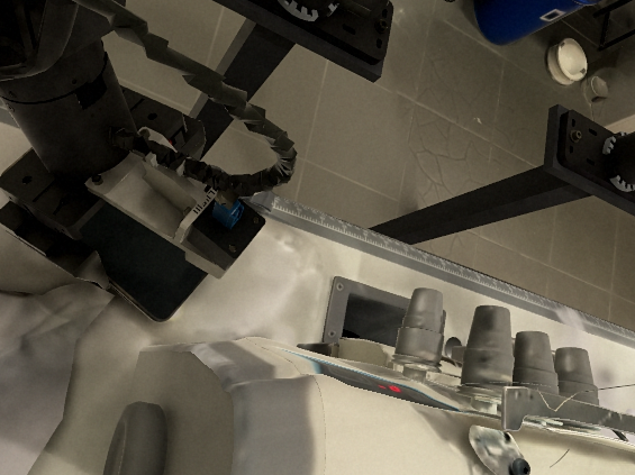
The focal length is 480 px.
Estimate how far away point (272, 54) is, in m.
0.51
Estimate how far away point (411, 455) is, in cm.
17.3
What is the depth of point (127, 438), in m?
0.23
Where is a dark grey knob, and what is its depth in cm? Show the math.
Position in the image: (483, 352)
Edges: (485, 388), (494, 305)
Size in the image = sqrt((494 - 485)**2 + (388 - 305)**2) = 83 px
Actual size ~ 4.2 cm
Distance = focal length * actual size / size in the image = 480 * 4.2 / 83 = 24.3 cm
